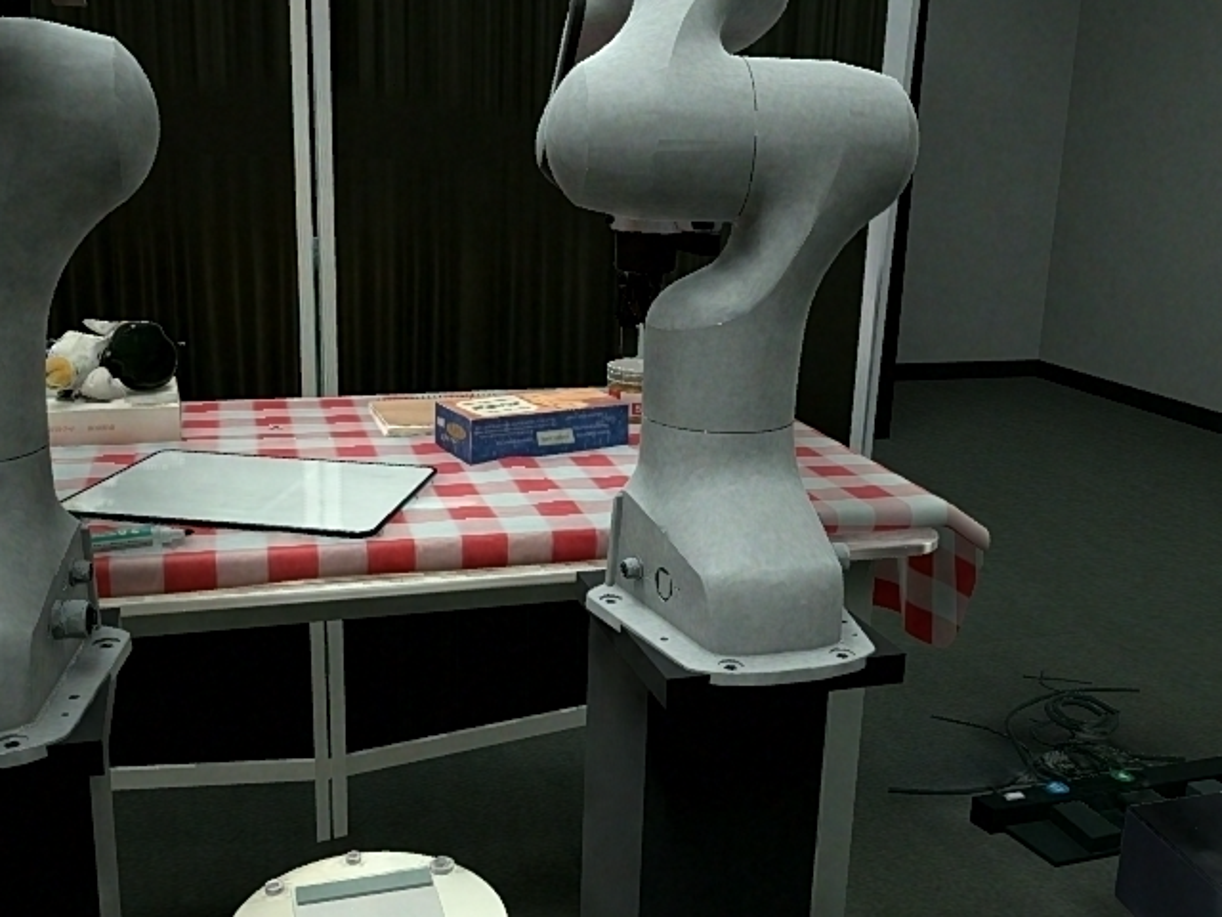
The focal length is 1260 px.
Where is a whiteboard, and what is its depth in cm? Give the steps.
Position in the image: (254, 497)
Edges: (95, 482), (408, 503)
Size in the image = √((408 - 95)² + (503 - 482)²) = 314 px
Real size ≈ 30.6 cm
Depth = focal length × real size / size in the image = 1260 × 30.6 / 314 = 122.8 cm
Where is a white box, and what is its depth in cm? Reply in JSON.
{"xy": [172, 426], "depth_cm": 139.4}
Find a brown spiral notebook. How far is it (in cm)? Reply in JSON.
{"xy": [417, 411], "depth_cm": 152.3}
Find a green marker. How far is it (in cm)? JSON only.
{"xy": [98, 539], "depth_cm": 103.2}
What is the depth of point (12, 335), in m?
0.723
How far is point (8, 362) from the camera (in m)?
0.724
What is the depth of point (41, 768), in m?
0.685
